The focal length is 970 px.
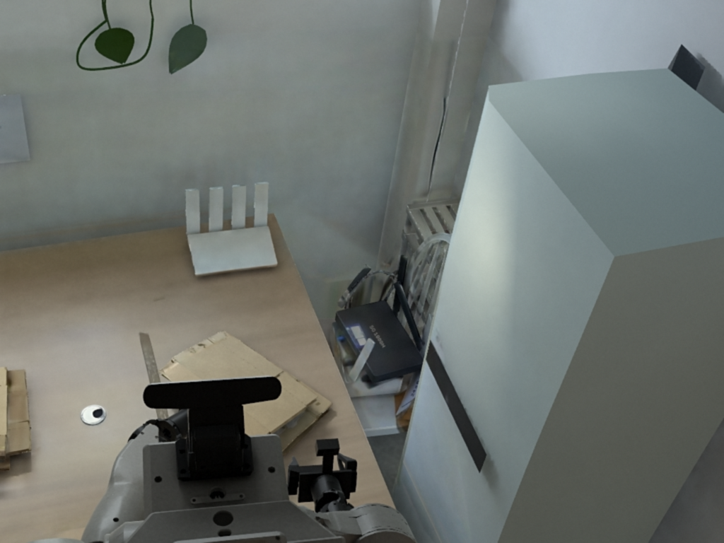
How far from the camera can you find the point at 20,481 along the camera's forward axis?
209.0 cm

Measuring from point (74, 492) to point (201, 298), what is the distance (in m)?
0.64

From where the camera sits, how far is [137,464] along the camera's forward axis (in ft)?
6.26

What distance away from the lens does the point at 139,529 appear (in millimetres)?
1120

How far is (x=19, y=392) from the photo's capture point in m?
2.21

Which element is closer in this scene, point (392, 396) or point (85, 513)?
point (85, 513)

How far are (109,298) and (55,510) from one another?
62.6 cm

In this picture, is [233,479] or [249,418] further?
[249,418]

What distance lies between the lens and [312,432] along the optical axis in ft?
7.45

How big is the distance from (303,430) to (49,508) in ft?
1.88

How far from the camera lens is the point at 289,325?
250.6 cm

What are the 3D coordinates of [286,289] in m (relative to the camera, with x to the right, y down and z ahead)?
(-0.201, 0.048, 2.598)

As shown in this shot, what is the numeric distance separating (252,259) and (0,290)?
0.65 metres

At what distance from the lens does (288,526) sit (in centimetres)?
114.2

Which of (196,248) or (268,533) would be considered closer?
(268,533)

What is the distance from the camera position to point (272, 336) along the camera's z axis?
8.113 feet

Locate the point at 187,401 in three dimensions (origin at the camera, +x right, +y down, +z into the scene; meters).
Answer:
(-0.222, 0.164, 1.233)
